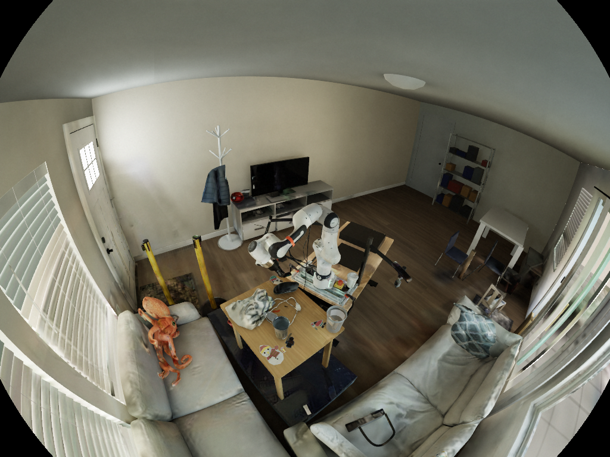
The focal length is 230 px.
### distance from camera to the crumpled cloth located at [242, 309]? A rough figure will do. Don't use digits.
Four feet

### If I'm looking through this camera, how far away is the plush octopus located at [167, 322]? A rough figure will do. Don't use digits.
Five feet

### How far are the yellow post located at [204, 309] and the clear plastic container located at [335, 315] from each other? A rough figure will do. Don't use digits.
Six feet

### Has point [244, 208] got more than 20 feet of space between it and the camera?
No

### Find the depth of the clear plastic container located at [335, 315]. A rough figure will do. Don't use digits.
Four feet

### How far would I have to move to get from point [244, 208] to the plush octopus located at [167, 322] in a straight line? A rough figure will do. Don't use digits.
Seven feet

